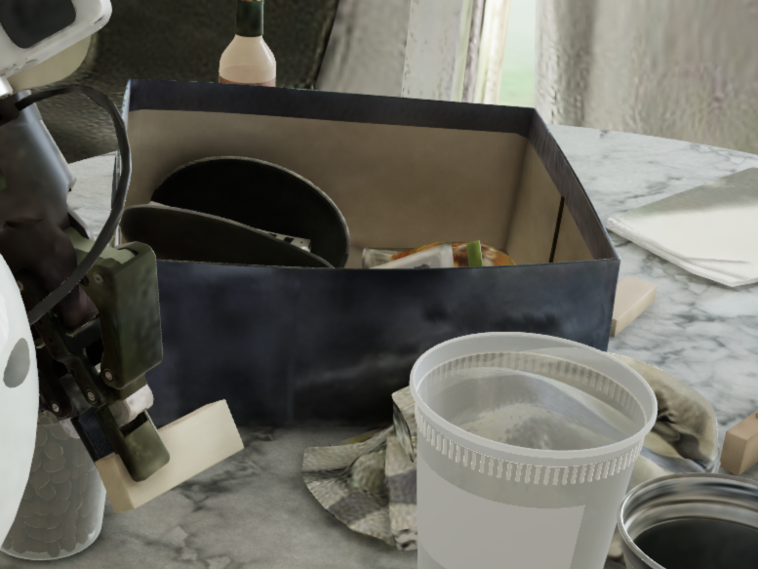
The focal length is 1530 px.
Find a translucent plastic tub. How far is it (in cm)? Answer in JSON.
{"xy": [538, 436], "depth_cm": 79.6}
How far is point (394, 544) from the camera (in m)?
0.846
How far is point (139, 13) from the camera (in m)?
2.489
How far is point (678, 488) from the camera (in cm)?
69.9
